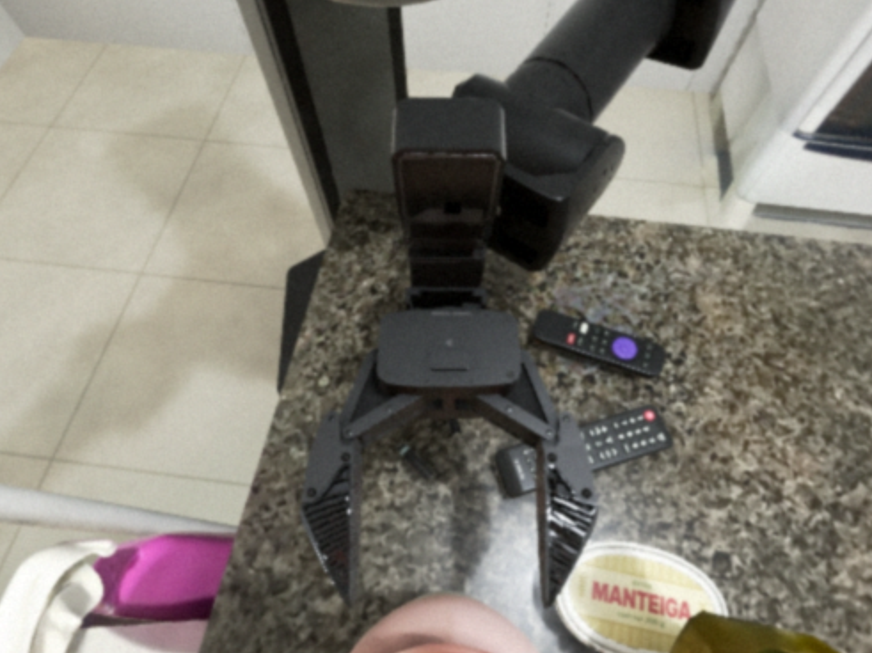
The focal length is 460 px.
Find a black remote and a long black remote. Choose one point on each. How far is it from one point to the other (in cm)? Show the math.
Black remote: pixel (633, 355), depth: about 46.4 cm
Long black remote: pixel (606, 444), depth: about 42.9 cm
Gap in the image plane: about 9.2 cm
Depth gap = 46.4 - 42.9 = 3.5 cm
Straight-line distance = sqrt(gap in the image plane^2 + depth gap^2) = sqrt(9.2^2 + 3.5^2) = 9.8 cm
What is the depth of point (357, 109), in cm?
55.2
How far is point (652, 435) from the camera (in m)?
0.433
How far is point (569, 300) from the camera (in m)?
0.519
